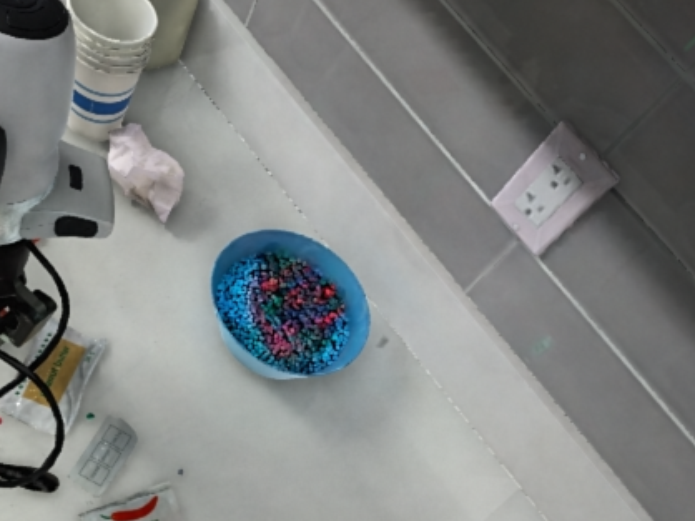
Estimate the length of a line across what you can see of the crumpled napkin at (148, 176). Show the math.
True size ≈ 11.0 cm
Endpoints: (108, 136), (176, 204)
Size in pixels = √((176 - 108)² + (204 - 136)²) = 96 px
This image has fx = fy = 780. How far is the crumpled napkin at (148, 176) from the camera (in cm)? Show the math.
Distance from the camera = focal length · true size / size in pixels = 780 · 11.0 / 96 = 89.4 cm
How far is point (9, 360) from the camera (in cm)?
52.4
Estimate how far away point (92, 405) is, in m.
0.741
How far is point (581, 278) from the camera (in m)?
0.730
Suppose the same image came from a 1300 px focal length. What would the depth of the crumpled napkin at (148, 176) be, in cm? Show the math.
Distance from the camera = focal length · true size / size in pixels = 1300 · 11.0 / 96 = 149.0 cm
